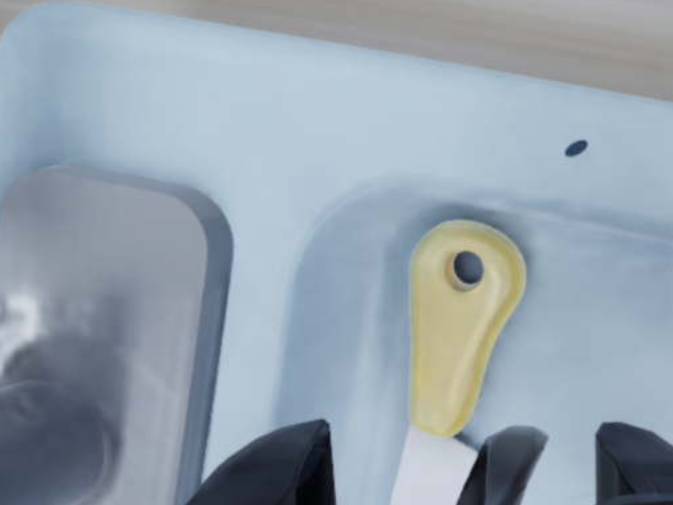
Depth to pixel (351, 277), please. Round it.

22 centimetres.

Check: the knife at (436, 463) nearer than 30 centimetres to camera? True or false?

True.

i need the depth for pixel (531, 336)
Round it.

23 centimetres.

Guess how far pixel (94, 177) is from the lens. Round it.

20 centimetres.

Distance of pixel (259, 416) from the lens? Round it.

20 centimetres.

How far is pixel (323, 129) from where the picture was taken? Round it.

19 centimetres.

